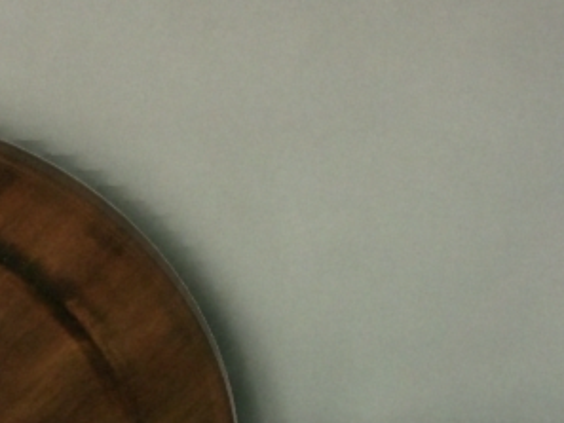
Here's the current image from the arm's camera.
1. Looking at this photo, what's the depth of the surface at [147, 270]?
0.150 m
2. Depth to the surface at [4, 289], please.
0.152 m
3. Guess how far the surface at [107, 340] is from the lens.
0.153 m
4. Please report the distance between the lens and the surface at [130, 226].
0.151 m
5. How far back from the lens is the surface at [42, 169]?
0.147 m
